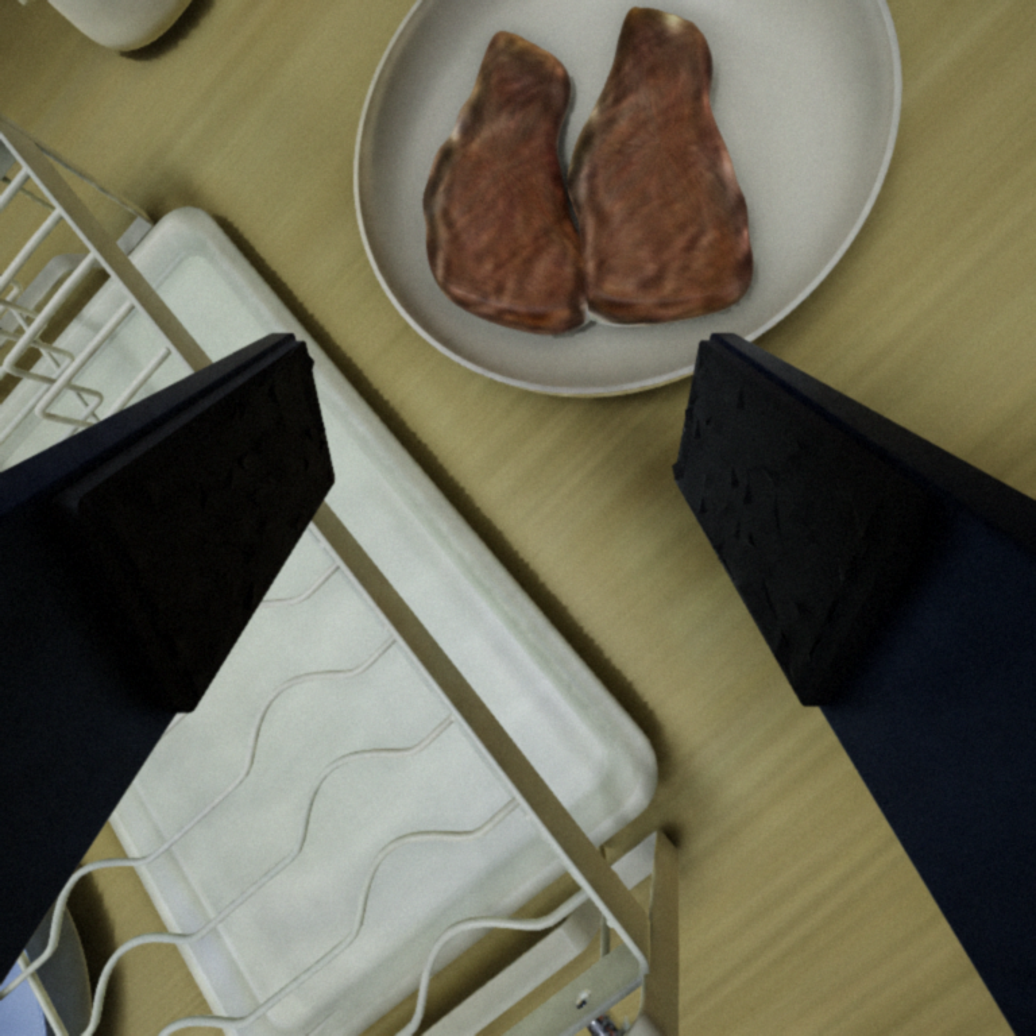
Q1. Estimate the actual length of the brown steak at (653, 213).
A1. ~13.6 centimetres

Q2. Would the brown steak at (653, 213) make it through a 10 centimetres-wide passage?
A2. yes

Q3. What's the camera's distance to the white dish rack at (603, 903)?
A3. ~14.0 centimetres

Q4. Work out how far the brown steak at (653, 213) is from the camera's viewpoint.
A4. ~20.5 centimetres

